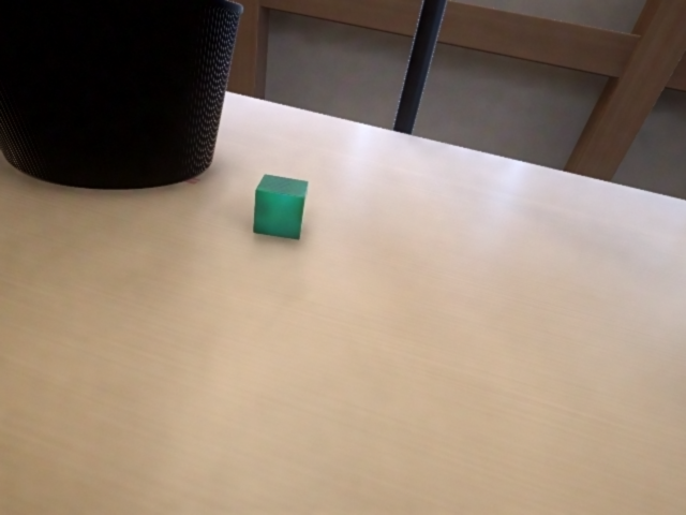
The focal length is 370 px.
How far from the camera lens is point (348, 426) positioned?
87mm

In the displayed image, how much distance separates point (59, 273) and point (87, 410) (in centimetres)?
5.7

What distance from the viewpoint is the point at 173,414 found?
8.2cm

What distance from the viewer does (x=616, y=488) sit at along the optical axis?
0.280ft

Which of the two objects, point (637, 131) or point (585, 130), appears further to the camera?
point (585, 130)

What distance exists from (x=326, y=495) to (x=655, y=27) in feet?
3.407

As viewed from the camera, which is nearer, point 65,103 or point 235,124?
point 65,103

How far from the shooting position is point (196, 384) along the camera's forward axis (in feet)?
0.293

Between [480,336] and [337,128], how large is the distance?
299 millimetres

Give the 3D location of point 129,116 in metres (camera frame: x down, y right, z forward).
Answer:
(-0.058, -0.088, 0.151)

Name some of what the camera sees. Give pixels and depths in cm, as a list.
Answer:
- green cube [283,219]: 15.4 cm

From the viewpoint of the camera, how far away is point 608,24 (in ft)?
2.614

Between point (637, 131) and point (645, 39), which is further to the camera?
point (637, 131)

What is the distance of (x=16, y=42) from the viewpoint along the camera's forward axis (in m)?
0.126

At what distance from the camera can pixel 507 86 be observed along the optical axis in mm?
894

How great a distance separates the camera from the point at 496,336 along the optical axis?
126 mm

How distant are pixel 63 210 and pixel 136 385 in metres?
0.100

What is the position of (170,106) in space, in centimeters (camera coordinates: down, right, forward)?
(-6.6, -7.5, 16.0)
